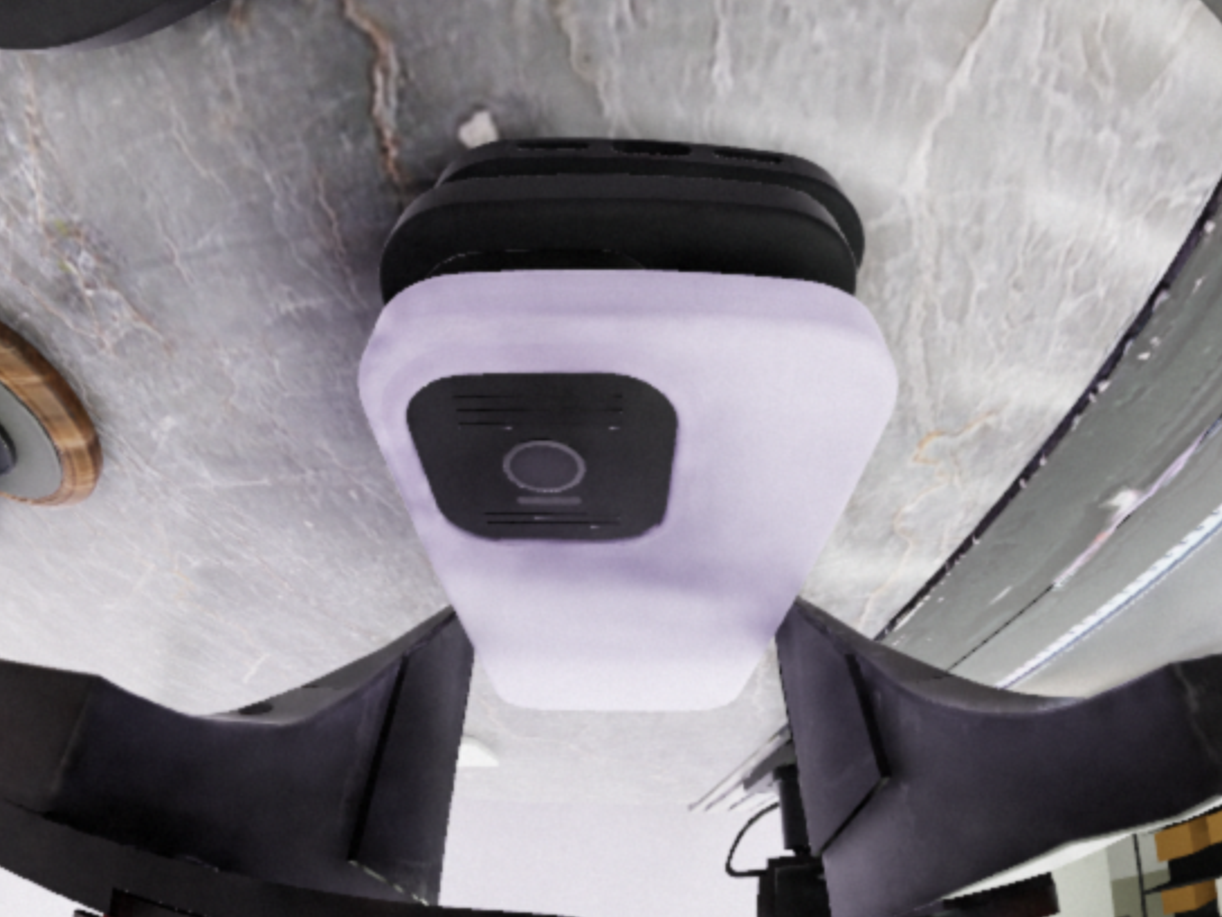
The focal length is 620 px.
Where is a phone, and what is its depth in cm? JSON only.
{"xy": [688, 511], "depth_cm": 10.0}
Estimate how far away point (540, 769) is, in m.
0.476
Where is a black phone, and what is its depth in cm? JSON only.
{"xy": [598, 149], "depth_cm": 8.3}
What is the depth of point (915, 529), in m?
0.186
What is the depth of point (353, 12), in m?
0.064
